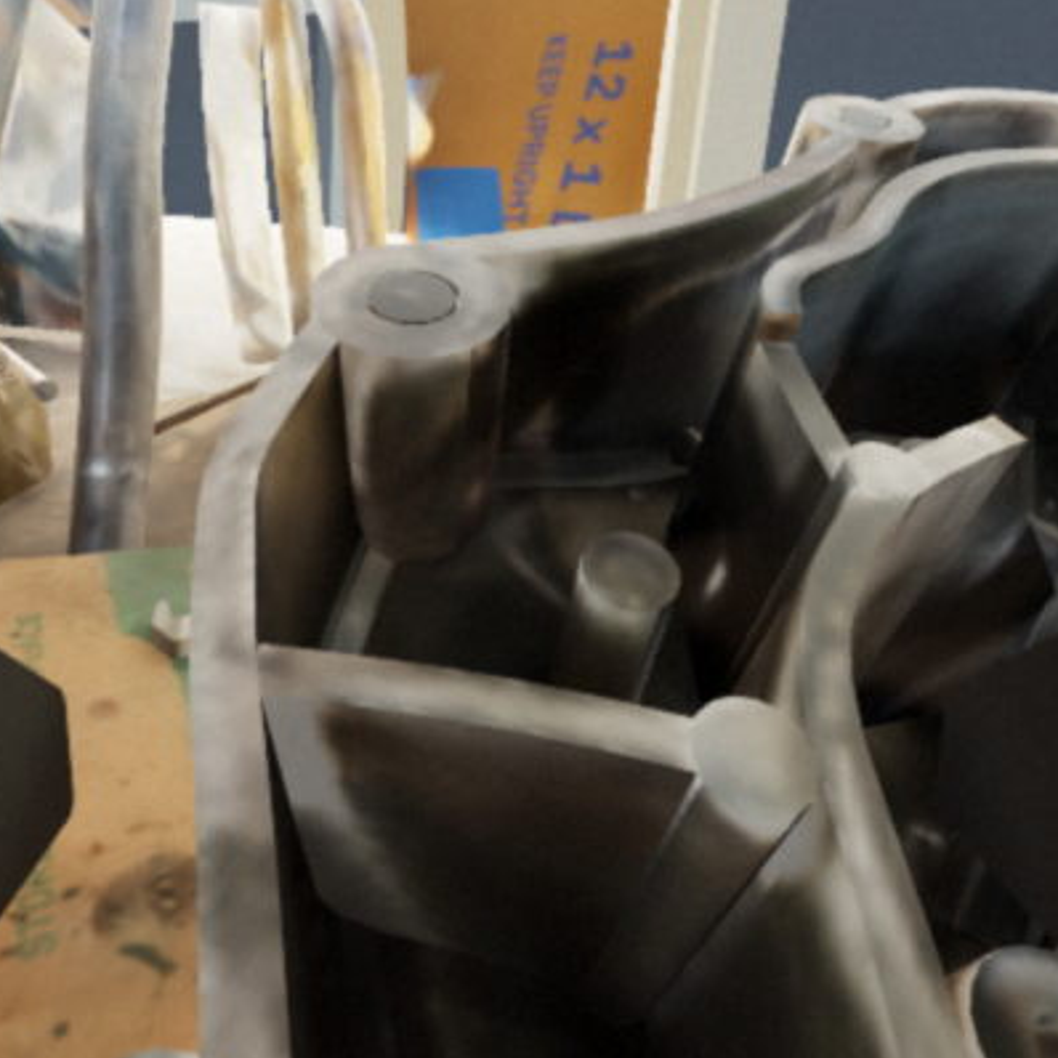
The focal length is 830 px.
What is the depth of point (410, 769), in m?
0.07
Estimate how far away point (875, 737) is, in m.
0.14
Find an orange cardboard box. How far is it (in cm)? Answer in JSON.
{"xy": [583, 123], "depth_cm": 75.1}
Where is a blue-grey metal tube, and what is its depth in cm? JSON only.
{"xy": [123, 25], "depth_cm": 47.6}
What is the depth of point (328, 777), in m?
0.07
